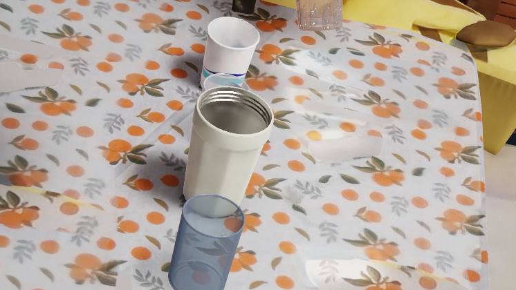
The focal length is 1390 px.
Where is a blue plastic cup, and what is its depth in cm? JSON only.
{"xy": [201, 252], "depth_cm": 143.5}
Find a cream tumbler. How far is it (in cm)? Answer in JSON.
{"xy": [226, 168], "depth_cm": 153.3}
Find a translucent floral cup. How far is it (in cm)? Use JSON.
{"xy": [317, 3], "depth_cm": 166.0}
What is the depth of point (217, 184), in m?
1.552
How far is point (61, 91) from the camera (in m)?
1.716
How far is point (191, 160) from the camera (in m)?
1.563
